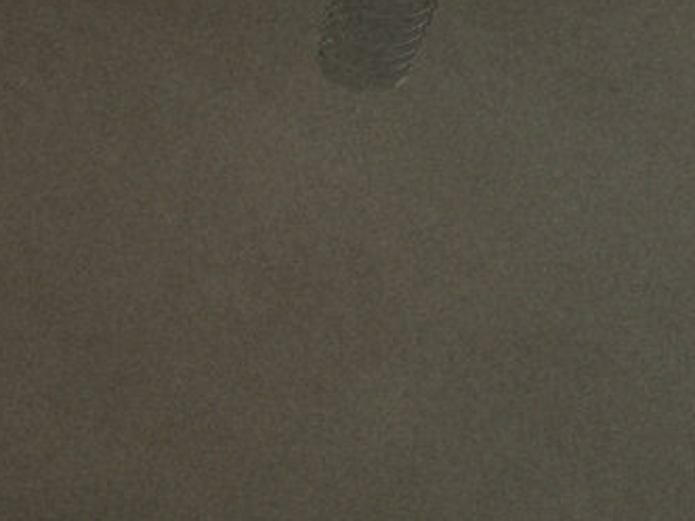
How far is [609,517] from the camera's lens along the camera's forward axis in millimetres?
254

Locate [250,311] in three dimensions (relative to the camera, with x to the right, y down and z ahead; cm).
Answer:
(-5.0, 2.5, 26.0)

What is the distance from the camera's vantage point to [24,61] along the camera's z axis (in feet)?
1.024

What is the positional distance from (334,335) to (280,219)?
6.9 cm

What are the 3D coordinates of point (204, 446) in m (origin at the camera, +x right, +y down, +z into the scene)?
(-0.063, 0.079, 0.225)

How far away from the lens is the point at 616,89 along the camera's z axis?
39.6 cm

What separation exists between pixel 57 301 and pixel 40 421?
0.190 feet

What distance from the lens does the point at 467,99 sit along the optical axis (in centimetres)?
36.7

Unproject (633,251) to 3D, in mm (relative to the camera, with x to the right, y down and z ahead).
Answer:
(134, -7, 328)

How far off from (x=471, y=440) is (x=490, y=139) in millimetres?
179

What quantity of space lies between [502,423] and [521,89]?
0.218 m

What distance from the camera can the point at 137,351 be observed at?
0.775 ft

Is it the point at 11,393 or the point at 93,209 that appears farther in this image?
the point at 93,209

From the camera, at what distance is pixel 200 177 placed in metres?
0.294

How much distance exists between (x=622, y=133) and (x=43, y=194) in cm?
34.2

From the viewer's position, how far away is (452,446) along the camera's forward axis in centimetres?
25.2

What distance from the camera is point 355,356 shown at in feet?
0.860

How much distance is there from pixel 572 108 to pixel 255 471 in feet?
0.958

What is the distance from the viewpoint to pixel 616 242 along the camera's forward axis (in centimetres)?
32.9
